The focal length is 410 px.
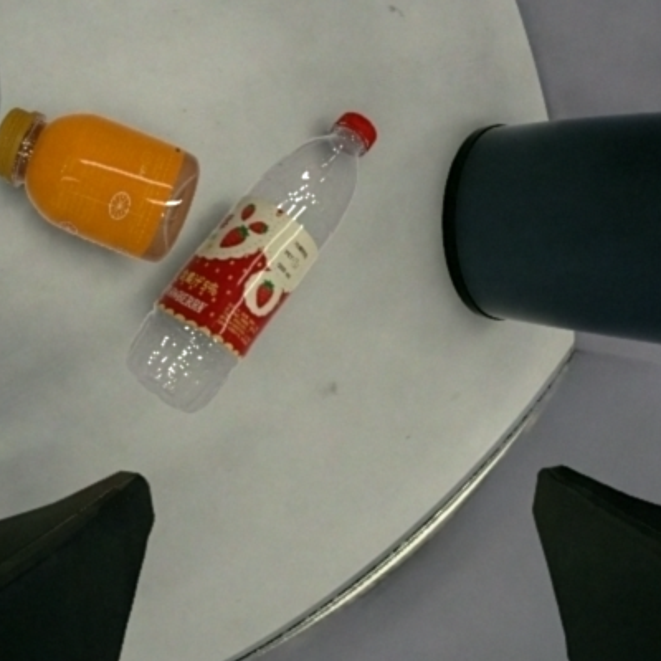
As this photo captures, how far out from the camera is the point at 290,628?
0.428 metres

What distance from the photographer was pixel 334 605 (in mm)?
455

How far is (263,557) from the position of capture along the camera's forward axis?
351 mm

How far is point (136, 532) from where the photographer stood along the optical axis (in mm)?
75

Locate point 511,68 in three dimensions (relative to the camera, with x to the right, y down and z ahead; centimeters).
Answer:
(24.1, -33.1, 41.5)

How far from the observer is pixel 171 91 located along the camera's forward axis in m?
0.218

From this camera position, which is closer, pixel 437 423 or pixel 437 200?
pixel 437 200

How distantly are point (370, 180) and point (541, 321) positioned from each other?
22.0cm

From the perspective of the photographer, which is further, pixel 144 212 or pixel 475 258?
pixel 475 258

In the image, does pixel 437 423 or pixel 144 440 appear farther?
pixel 437 423

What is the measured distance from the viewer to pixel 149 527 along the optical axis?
0.081 meters

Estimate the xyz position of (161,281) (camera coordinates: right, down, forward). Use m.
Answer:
(-0.110, -0.029, 0.248)

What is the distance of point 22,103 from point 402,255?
0.325 metres

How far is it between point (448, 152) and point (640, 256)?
0.715ft

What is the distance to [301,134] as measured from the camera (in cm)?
27.9

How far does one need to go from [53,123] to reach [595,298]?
1.279 ft

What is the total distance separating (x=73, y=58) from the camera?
175 mm
